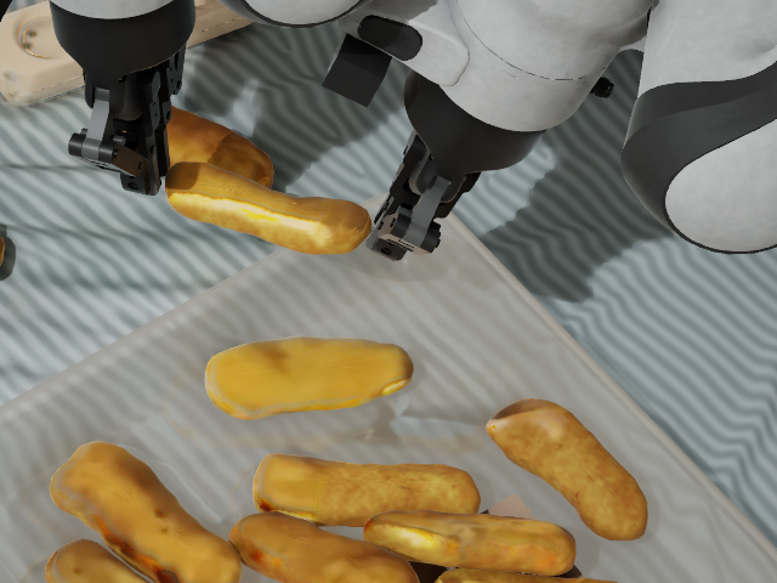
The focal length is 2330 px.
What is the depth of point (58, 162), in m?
1.446
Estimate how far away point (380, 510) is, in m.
1.295
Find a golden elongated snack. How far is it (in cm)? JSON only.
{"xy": [336, 363], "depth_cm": 135.1}
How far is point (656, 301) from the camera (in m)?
1.425
